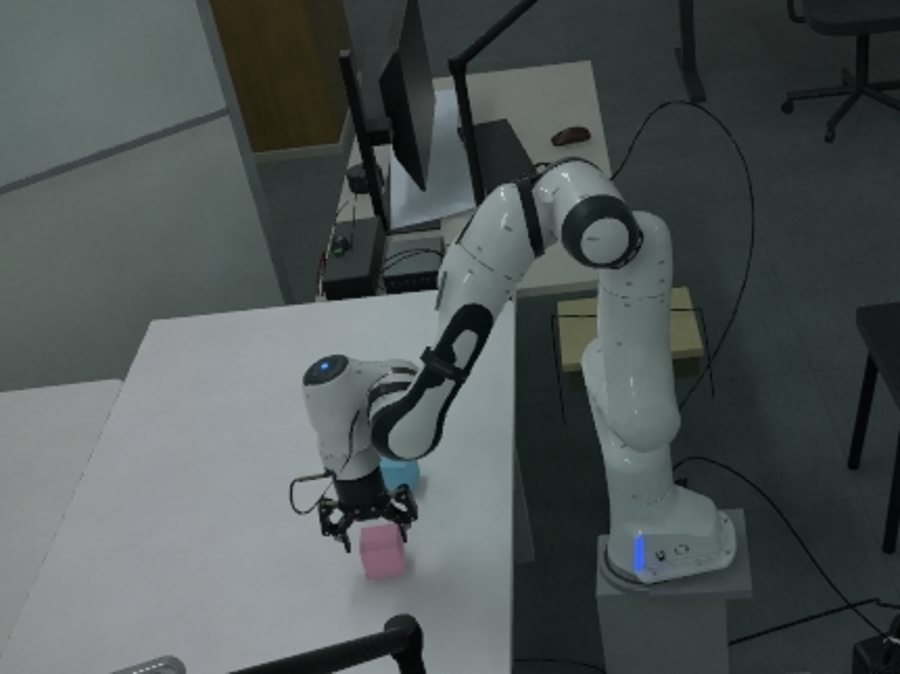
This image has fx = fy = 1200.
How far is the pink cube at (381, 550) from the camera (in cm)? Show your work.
Actual size ≈ 8.4 cm
Endpoints: (378, 526), (386, 577)
Size in pixels = √((386 - 378)² + (577 - 526)²) = 52 px
Distance = focal length × actual size / size in pixels = 1200 × 8.4 / 52 = 193.8 cm
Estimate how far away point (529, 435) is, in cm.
349.2
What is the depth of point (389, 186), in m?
3.21
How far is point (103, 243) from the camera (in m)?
2.85
